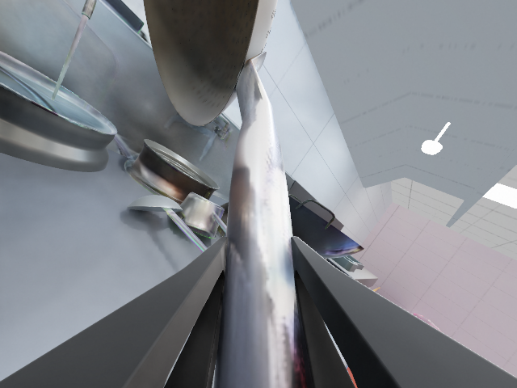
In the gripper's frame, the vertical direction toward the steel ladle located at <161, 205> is down.
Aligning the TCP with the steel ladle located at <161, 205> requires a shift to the left.
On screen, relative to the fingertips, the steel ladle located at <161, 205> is higher.
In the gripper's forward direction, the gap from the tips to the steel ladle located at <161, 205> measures 331 mm.
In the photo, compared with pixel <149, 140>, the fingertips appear lower.
